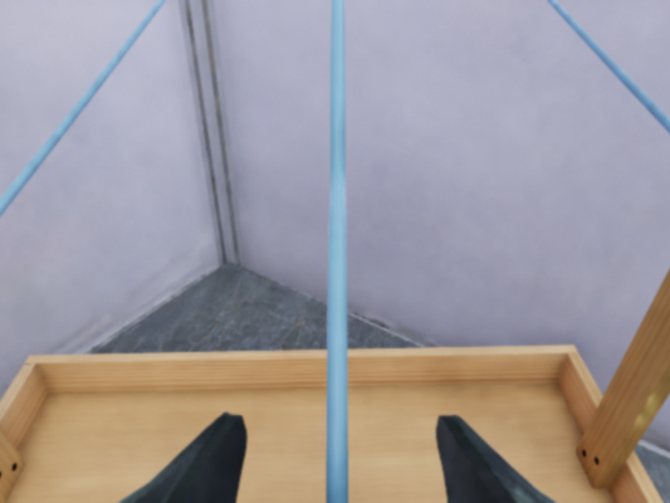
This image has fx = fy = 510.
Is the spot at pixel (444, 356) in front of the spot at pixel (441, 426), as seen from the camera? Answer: no
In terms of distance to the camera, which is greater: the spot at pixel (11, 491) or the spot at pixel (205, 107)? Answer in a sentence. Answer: The spot at pixel (205, 107) is farther.
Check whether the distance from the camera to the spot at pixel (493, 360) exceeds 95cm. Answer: no
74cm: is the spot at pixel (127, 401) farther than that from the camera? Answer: no
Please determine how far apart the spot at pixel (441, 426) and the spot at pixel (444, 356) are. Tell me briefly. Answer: Best guess: 42.5cm.
